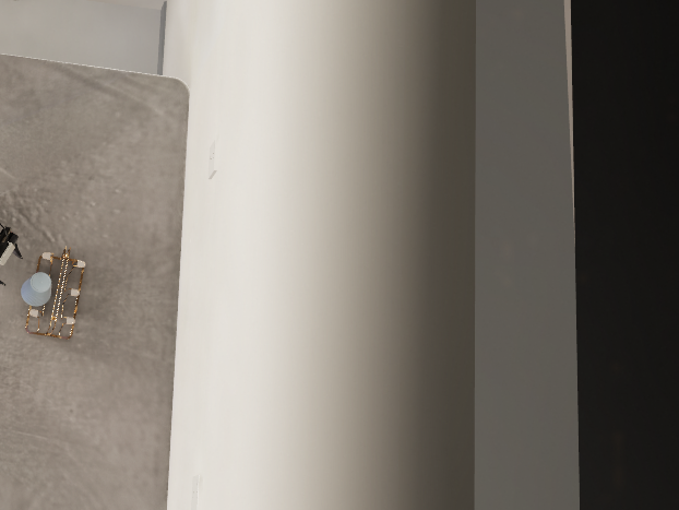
the depth at the blue cup near <33, 295>?
A) 6.59 m B) 3.52 m
Answer:
B
What's farther from the viewpoint: the spot at <245, 138> or the gold wire cup holder near <44, 255>?
A) the gold wire cup holder near <44, 255> B) the spot at <245, 138>
Answer:
A
i need the depth for the spot at <52, 334>
A) 7.35 m B) 3.62 m C) 14.90 m D) 1.79 m
Answer:
B
The gold wire cup holder near <44, 255> and the blue cup near <33, 295>: distance?
A) 0.07 m B) 0.12 m C) 0.04 m D) 0.02 m
Answer:
B
Estimate the distance between the camera and the spot at <345, 436>.
A) 0.60 m B) 1.08 m C) 1.96 m D) 3.54 m
Answer:
C
